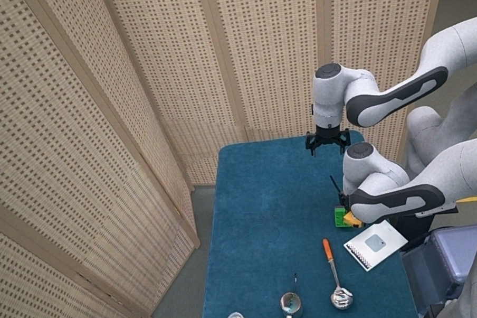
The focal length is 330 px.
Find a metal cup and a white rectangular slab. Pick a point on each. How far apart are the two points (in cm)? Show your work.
Metal cup: pixel (288, 305), depth ≈ 113.6 cm
White rectangular slab: pixel (375, 239), depth ≈ 123.6 cm
Offset across the image ≈ 38.3 cm
Depth offset = 123.6 - 113.6 = 10.0 cm
Total distance = √(offset across the image² + depth offset²) = √(38.3² + 10.0²) = 39.6 cm
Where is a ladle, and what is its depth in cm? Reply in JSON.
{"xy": [343, 302], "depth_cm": 111.4}
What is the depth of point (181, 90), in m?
1.823
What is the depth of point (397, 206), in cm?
74.1
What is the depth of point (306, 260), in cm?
123.3
